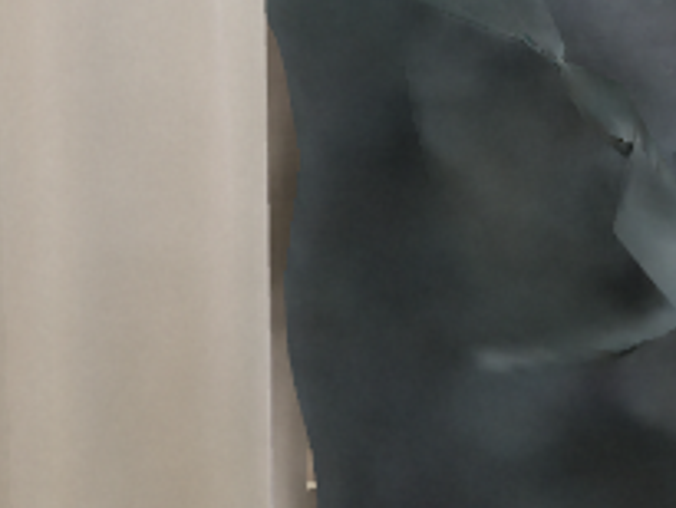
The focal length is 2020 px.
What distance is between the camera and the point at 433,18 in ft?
0.531

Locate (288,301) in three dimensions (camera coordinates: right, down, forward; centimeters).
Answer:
(-0.4, 0.4, 18.0)

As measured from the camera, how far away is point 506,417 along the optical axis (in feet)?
0.534

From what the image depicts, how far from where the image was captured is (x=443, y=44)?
0.163 meters

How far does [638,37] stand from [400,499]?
0.145 ft

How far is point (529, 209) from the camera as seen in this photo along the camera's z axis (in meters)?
0.161

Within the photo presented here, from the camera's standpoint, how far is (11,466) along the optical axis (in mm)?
77

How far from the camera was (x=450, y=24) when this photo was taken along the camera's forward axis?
162mm

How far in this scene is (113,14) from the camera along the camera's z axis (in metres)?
0.074

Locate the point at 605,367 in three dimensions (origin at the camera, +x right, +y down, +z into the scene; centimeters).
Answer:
(2.0, 0.8, 15.5)

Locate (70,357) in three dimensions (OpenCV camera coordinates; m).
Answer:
(-0.010, 0.004, 0.076)

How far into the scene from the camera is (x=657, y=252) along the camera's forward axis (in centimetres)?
14.6

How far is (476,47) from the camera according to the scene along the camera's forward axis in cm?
16.3
